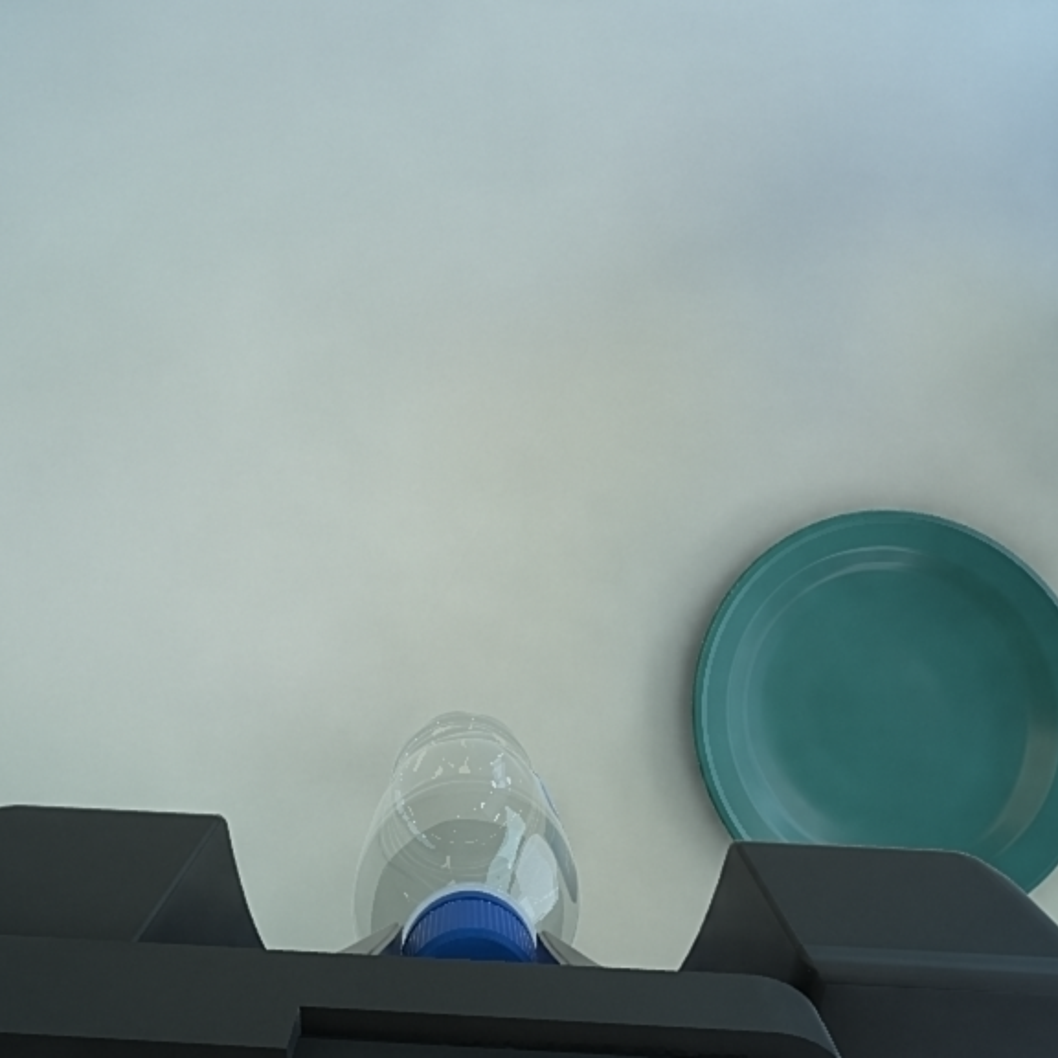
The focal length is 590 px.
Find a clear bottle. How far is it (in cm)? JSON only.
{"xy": [483, 803], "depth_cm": 15.3}
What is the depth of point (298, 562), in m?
0.262
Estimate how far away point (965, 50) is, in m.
0.287
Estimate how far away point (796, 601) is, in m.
0.256
